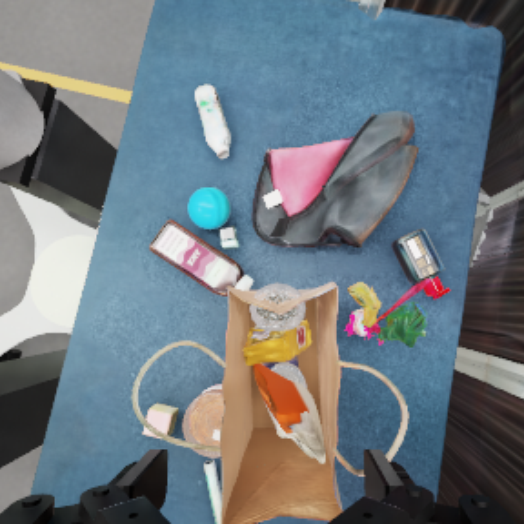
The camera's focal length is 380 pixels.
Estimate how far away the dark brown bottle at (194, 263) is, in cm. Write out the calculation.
True size ≈ 5.4 cm
Endpoints: (187, 275), (208, 244)
Apparent size = √((208 − 187)² + (275 − 244)²) = 37 px
Distance = focal length × true size ÷ apparent size = 380 × 5.4 ÷ 37 = 55.5 cm
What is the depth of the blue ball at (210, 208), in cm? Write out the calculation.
True size ≈ 6.2 cm
Endpoints: (187, 208), (230, 208)
Apparent size = 230 − 187 = 43 px
Distance = focal length × true size ÷ apparent size = 380 × 6.2 ÷ 43 = 54.8 cm
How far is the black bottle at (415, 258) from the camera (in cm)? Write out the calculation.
True size ≈ 5.6 cm
Endpoints: (400, 266), (435, 249)
Apparent size = √((435 − 400)² + (266 − 249)²) = 39 px
Distance = focal length × true size ÷ apparent size = 380 × 5.6 ÷ 39 = 54.6 cm
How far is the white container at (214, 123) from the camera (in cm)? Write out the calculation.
True size ≈ 12.0 cm
Endpoints: (205, 85), (223, 158)
Apparent size = √((223 − 205)² + (158 − 85)²) = 75 px
Distance = focal length × true size ÷ apparent size = 380 × 12.0 ÷ 75 = 60.8 cm
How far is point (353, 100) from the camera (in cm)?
62.8
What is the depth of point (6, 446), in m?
0.68
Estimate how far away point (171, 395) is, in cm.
58.0
